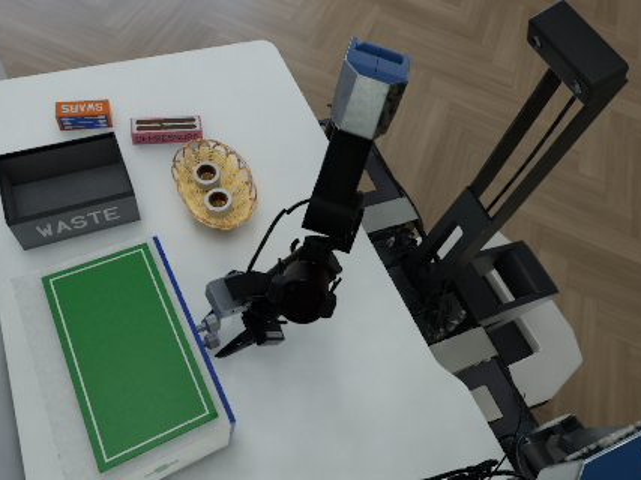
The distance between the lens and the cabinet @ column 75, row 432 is 50.3 cm.
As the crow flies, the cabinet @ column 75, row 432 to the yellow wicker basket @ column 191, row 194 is 42.2 cm.
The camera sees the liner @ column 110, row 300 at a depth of 57.5 cm.
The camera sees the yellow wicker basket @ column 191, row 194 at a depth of 82.2 cm.
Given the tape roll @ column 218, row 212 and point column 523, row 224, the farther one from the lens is point column 523, row 224.
